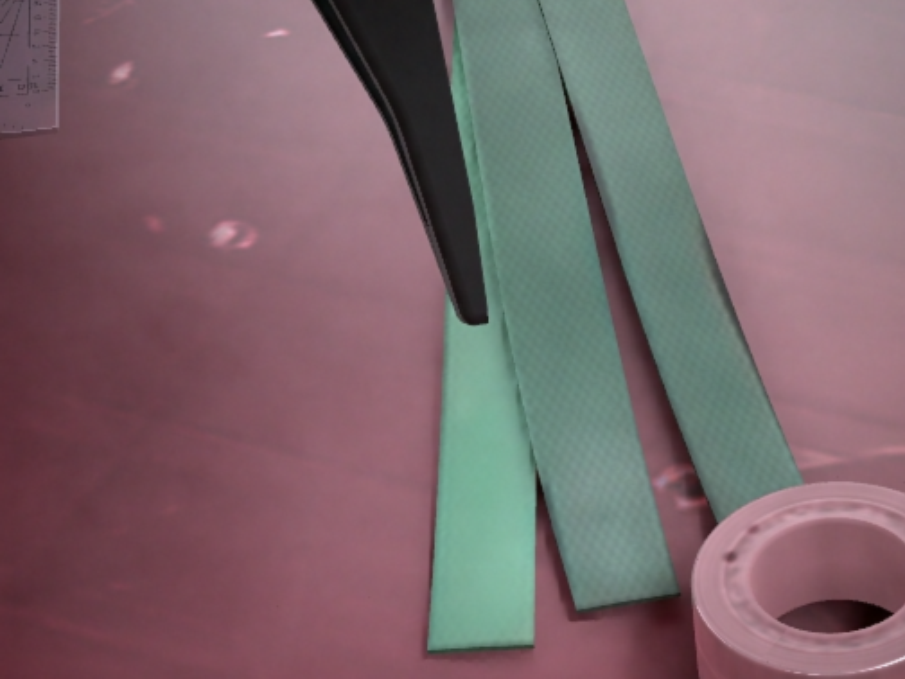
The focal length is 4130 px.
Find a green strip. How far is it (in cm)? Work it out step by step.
Location: (546, 338)
Endpoints: (488, 226), (586, 203)
Size in pixels = √((586 − 488)² + (226 − 203)²) = 101 px
Actual size ≈ 1.7 cm
Distance = focal length × actual size / size in pixels = 4130 × 1.7 / 101 = 69.5 cm
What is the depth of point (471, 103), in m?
0.72
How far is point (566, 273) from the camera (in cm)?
68.5
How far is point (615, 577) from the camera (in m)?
0.63
